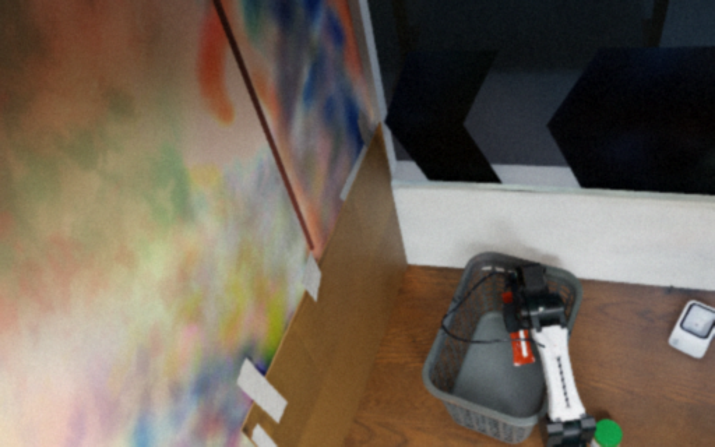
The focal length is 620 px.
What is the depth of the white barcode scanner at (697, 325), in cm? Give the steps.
Actual size ≈ 13.8 cm
Opposite edges: (684, 351), (707, 306)
Size in the image = √((707 - 684)² + (351 - 306)²) = 51 px
Distance = focal length × actual size / size in the image = 620 × 13.8 / 51 = 167.8 cm
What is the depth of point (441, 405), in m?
1.723
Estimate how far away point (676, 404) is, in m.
1.609
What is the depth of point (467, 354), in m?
1.767
